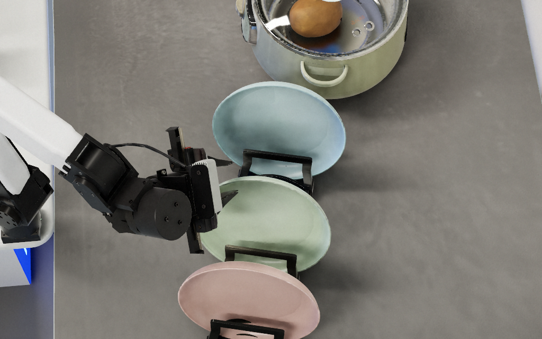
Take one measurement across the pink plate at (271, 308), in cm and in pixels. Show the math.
True size ≈ 19.2 cm
Opposite edges: (178, 291), (317, 305)
Size in the image = √((317 − 178)² + (305 − 291)²) = 140 px
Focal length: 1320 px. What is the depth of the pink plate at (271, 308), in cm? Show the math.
Depth = focal length × true size / size in the image = 1320 × 19.2 / 140 = 181.0 cm
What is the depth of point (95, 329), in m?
1.905
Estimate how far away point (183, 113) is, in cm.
207.2
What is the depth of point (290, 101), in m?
1.922
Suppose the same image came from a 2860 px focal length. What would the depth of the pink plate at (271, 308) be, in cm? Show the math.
Depth = focal length × true size / size in the image = 2860 × 19.2 / 140 = 392.2 cm
